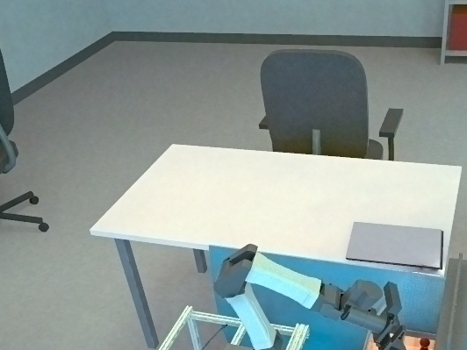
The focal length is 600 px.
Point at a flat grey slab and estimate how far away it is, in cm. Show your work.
Location: (416, 254)
Edges: (349, 240), (443, 249)
Size in pixels = sqrt((443 - 349)^2 + (249 - 240)^2) = 94 px
Physical size ≈ 30.8 cm
Depth = focal length * physical size / size in pixels = 600 * 30.8 / 94 = 196.6 cm
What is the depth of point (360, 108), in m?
2.517
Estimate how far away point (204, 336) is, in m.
2.744
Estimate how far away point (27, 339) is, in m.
2.819
